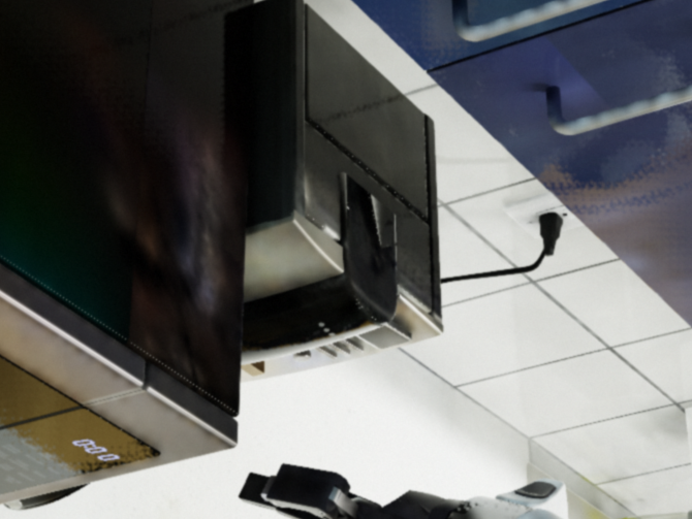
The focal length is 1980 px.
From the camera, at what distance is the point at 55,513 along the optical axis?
1.619 m

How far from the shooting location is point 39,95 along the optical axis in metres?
1.156

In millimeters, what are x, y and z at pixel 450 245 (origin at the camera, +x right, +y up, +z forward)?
(107, 15, 2027)

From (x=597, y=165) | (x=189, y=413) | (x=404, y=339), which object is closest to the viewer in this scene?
(x=597, y=165)

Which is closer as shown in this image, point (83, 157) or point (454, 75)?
point (454, 75)

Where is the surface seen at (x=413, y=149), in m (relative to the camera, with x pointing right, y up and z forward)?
(0.052, 0.085, 1.528)

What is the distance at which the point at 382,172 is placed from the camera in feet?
4.818

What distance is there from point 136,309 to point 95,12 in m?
0.190

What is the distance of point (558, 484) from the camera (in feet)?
4.396

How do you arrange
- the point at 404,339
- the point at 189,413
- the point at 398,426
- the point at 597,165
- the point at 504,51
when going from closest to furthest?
the point at 504,51
the point at 597,165
the point at 189,413
the point at 404,339
the point at 398,426

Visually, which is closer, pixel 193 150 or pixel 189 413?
pixel 189 413

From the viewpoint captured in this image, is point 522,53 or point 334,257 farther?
point 334,257

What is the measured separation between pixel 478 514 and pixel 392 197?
0.973 ft

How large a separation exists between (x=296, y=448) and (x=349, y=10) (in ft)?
1.739

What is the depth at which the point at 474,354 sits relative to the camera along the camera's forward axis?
89.26 inches

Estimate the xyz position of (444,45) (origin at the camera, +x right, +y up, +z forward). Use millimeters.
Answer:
(51, 110, 1020)

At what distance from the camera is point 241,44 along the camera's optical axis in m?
1.389

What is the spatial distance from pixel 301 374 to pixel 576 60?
103.8 centimetres

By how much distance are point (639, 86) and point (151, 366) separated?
34.2 cm

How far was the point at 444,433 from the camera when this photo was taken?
230.0 centimetres

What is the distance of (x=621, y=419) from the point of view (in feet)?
8.066

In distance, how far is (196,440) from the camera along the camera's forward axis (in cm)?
124.4

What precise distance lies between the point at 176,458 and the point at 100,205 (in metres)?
0.185
